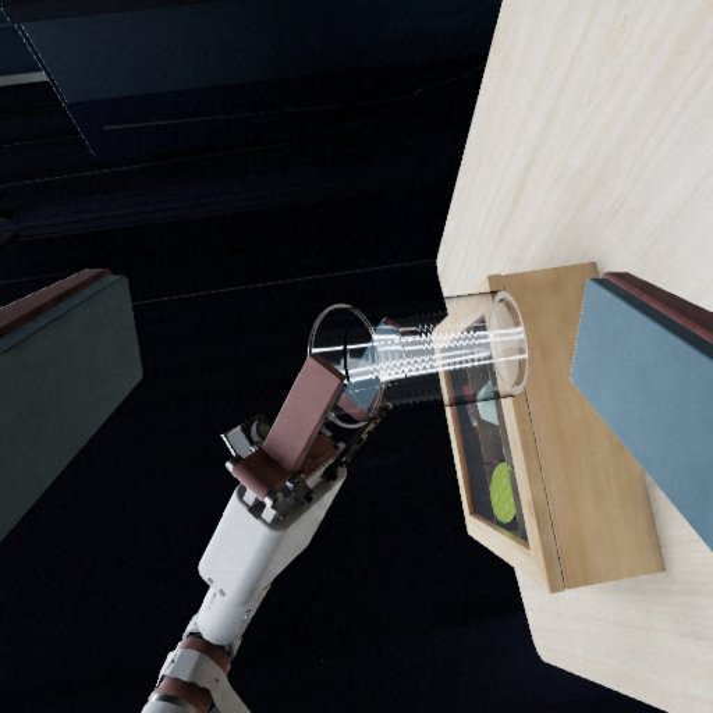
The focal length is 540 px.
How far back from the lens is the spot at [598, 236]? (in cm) 40.4 centimetres
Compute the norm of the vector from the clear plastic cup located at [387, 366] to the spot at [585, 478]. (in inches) 8.5 inches
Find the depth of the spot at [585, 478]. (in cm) 38.8 centimetres
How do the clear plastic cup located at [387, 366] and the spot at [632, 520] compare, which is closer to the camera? the clear plastic cup located at [387, 366]
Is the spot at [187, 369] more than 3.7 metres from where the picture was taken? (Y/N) N
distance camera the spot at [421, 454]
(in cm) 190.4 centimetres
